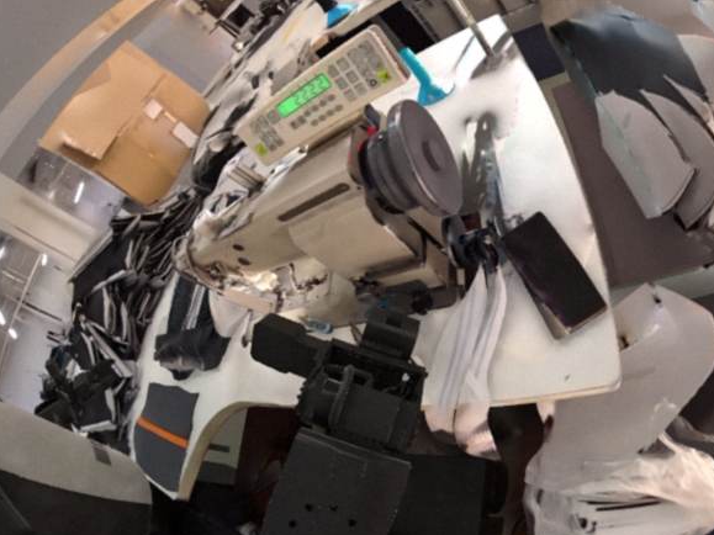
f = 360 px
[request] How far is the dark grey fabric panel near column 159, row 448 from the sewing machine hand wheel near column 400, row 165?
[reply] around 102.2 cm
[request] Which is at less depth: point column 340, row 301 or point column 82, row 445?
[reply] point column 82, row 445
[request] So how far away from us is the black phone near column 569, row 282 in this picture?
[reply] around 37.3 cm
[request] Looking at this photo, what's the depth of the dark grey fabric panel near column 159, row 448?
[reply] around 84.1 cm
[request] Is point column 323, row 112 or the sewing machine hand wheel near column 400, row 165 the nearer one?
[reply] the sewing machine hand wheel near column 400, row 165
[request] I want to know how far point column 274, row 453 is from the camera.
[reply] around 118.3 cm
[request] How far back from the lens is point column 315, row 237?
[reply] around 43.6 cm
